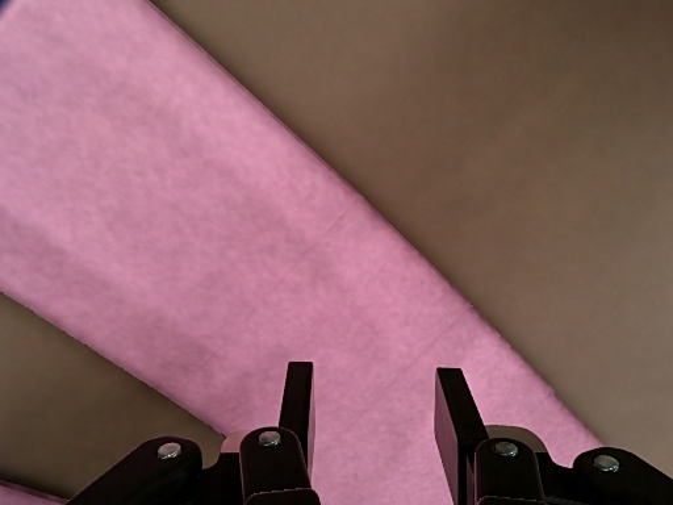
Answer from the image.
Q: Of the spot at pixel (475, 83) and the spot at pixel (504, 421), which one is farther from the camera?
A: spot at pixel (504, 421)
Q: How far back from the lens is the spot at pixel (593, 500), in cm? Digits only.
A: 11.4
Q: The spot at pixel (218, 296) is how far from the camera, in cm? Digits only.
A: 25.3
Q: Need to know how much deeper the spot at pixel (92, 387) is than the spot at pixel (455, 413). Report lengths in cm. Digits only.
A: 11.6
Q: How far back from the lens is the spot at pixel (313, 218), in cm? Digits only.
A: 25.2
